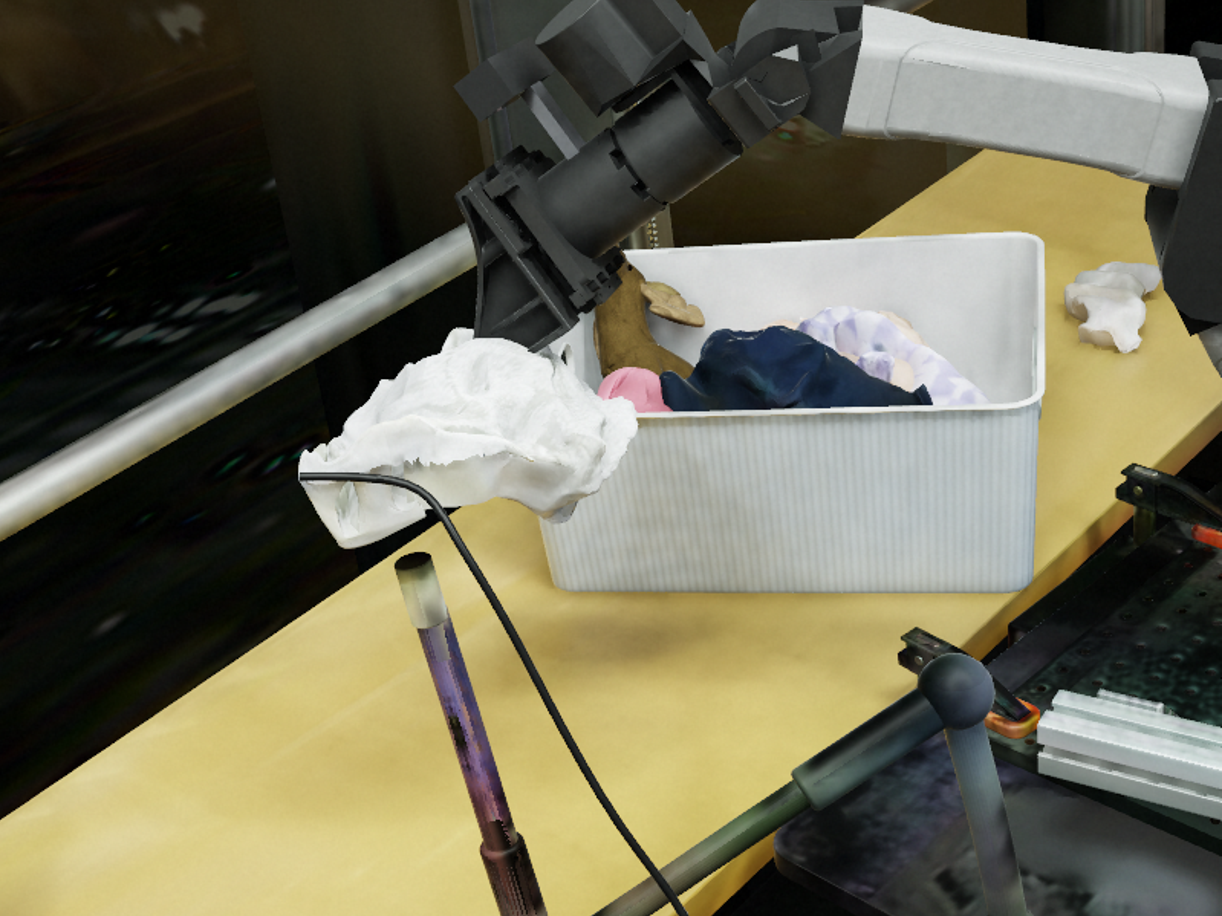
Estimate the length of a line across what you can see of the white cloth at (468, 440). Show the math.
True size ≈ 10.0 cm
Endpoints: (456, 506), (489, 338)
Size in pixels = sqrt((489 - 456)^2 + (506 - 338)^2) = 171 px
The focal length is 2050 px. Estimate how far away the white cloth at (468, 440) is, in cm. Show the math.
Distance from the camera = focal length * true size / size in pixels = 2050 * 10.0 / 171 = 119.9 cm
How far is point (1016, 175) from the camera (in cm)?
213.6
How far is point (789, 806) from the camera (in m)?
1.008
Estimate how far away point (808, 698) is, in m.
1.418
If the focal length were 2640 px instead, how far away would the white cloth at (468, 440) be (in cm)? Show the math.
Distance from the camera = focal length * true size / size in pixels = 2640 * 10.0 / 171 = 154.4 cm
